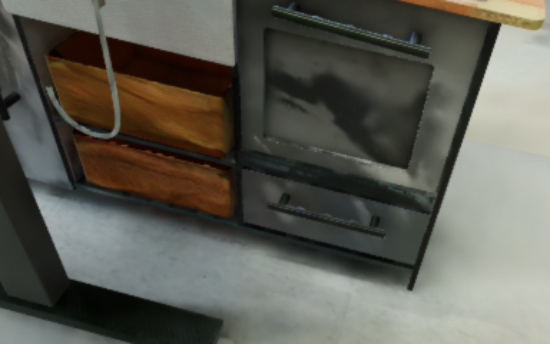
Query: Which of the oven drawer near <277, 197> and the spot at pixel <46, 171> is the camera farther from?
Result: spot at pixel <46, 171>
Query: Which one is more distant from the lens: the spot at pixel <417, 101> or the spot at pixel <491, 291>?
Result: spot at pixel <491, 291>
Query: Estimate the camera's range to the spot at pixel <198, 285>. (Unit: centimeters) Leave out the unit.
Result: 99.3
